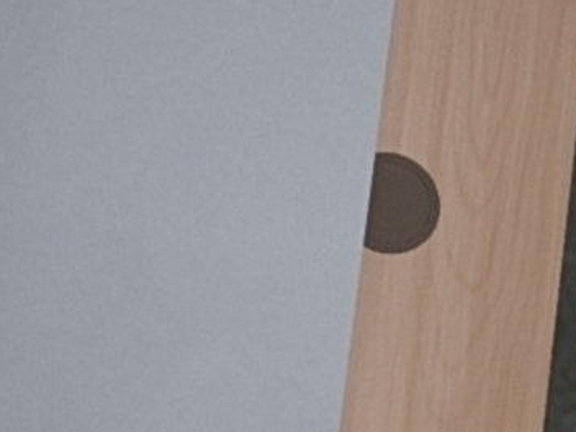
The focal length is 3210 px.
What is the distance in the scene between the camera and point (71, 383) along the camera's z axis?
1.398 meters

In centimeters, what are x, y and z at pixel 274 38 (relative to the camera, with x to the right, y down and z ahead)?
(-0.6, -8.1, 146.6)

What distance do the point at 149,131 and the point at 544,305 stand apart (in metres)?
0.199

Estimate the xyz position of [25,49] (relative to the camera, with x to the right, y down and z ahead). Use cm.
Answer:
(-11.8, -7.4, 143.9)

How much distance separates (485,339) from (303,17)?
0.554 feet

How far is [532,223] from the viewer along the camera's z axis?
1.485 meters

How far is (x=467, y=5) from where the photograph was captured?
151.0 centimetres

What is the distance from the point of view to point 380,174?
4.838 feet

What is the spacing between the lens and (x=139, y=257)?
4.663ft

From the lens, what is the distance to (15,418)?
1388 millimetres

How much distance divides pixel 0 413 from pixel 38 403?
0.67 inches

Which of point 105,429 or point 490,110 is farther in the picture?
point 490,110

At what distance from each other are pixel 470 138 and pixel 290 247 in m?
0.111

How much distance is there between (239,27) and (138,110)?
0.208ft

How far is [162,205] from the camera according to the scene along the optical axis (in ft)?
4.695

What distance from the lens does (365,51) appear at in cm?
147.4

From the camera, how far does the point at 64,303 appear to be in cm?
140.8

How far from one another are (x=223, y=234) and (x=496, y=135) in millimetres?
147

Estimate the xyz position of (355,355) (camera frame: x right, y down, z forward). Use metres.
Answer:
(0.031, 0.063, 1.447)
